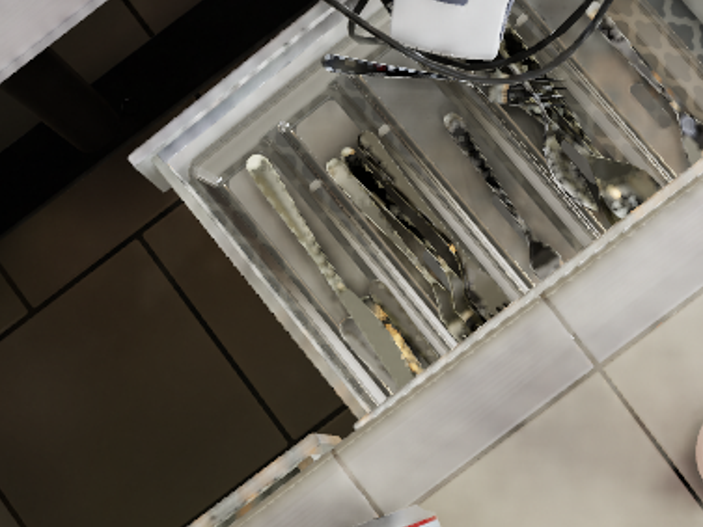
Question: Is the surface at (62, 513) nearer to the camera than the silver utensil near (564, 174), or the other way round?
Options: the silver utensil near (564, 174) | the surface at (62, 513)
Answer: the silver utensil near (564, 174)

Question: Guess how far the surface at (280, 388) is from the lens.
Options: 4.18 meters | 1.92 meters
Answer: 1.92 meters

Question: Which one is more distant from the lens: the surface at (19, 189) or the surface at (450, 144)?
Options: the surface at (450, 144) | the surface at (19, 189)
Answer: the surface at (19, 189)

Question: What depth does the camera see the silver spoon near (629, 189) at?
Options: 0.72 meters | 1.21 meters | 2.05 meters
Answer: 1.21 meters

Question: How far is the surface at (325, 280) from where the picture was taken?
Options: 1.24 meters | 0.30 meters | 0.60 meters | 0.14 meters
Answer: 1.24 meters

Question: Measure how far the surface at (280, 388) and the silver utensil near (564, 174) are from each other.
Options: 0.77 meters | 0.37 meters
Answer: 0.77 meters

Question: Check: the silver knife near (401, 377) nearer than 2.7 meters to camera?
Options: Yes | No
Answer: Yes

